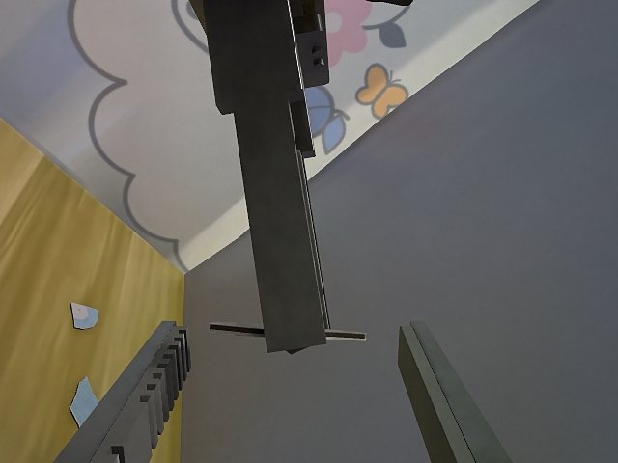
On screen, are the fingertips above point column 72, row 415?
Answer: yes
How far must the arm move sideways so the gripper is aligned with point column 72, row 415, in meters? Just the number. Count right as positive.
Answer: -0.174
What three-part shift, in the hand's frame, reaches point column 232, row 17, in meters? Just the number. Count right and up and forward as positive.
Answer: [-0.013, 0.080, 0.005]
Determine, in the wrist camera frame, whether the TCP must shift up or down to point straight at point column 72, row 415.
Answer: down
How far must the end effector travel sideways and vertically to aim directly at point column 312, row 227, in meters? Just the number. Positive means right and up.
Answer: [0.005, 0.026]
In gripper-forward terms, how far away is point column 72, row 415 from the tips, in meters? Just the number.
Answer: 0.200
